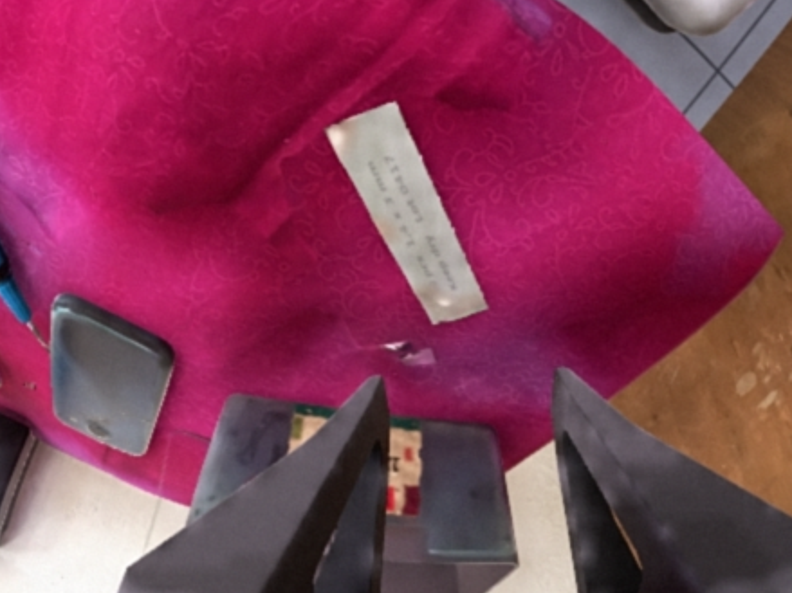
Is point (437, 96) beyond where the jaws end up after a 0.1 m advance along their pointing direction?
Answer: no
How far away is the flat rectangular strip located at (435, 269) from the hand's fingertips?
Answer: It's 0.065 m.
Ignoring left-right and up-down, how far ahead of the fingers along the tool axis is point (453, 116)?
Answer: Something like 0.058 m.
